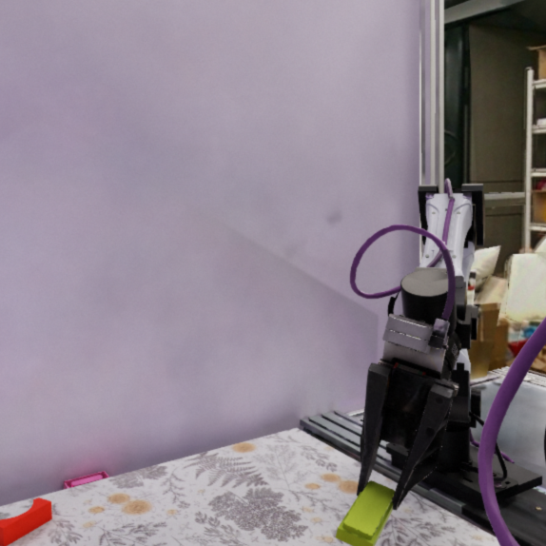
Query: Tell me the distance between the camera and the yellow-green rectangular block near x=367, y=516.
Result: 585 mm
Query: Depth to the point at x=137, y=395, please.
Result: 1037 mm
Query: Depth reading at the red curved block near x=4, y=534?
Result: 805 mm
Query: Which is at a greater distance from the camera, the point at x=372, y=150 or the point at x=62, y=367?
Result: the point at x=372, y=150
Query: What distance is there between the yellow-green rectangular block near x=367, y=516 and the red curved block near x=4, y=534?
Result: 481 mm
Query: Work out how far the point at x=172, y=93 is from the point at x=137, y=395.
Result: 487 mm
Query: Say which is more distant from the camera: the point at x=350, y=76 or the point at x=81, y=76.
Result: the point at x=350, y=76
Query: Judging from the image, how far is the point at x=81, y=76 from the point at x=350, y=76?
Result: 512 mm
